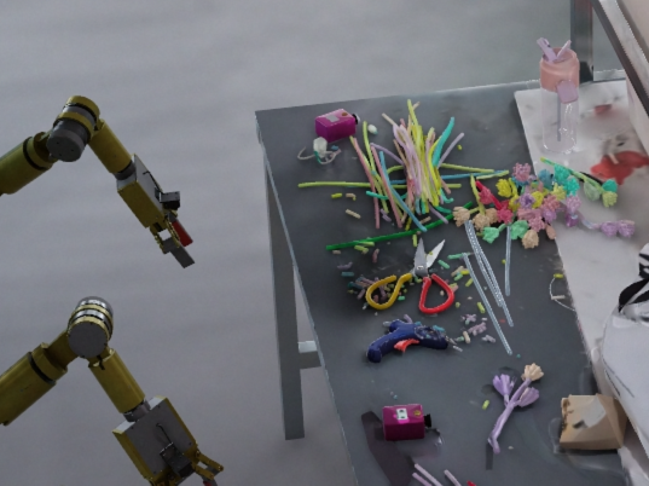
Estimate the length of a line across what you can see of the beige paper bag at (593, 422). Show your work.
True size ≈ 8.8 cm
Opposite edges: (592, 449), (596, 392)
Apparent size = sqrt((596 - 592)^2 + (449 - 392)^2) = 57 px
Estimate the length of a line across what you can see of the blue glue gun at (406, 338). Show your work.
True size ≈ 12.8 cm
Opposite edges: (371, 343), (445, 333)
Apparent size = sqrt((445 - 371)^2 + (343 - 333)^2) = 75 px
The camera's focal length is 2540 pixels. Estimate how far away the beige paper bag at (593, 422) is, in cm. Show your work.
Distance = focal length * true size / apparent size = 2540 * 8.8 / 57 = 392.1 cm
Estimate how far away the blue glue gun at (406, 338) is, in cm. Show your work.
Distance = focal length * true size / apparent size = 2540 * 12.8 / 75 = 433.5 cm
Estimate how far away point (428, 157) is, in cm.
465.8
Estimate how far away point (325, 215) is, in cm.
456.4
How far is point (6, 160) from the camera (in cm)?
441.5
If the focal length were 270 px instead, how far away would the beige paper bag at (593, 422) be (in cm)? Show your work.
Distance = focal length * true size / apparent size = 270 * 8.8 / 57 = 41.7 cm
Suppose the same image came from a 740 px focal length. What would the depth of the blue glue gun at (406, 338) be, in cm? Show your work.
Distance = focal length * true size / apparent size = 740 * 12.8 / 75 = 126.3 cm
